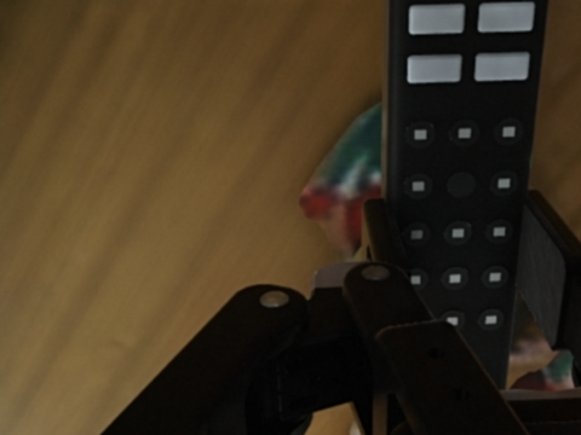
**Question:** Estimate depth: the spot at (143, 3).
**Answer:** Looks like 187 mm.

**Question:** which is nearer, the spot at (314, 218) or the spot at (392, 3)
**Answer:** I'd say the spot at (392, 3).

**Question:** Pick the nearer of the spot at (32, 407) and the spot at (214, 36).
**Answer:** The spot at (214, 36) is the nearer one.

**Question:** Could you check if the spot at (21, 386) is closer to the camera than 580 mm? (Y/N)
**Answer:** Y

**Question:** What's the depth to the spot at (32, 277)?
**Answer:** Roughly 219 mm from the viewpoint.

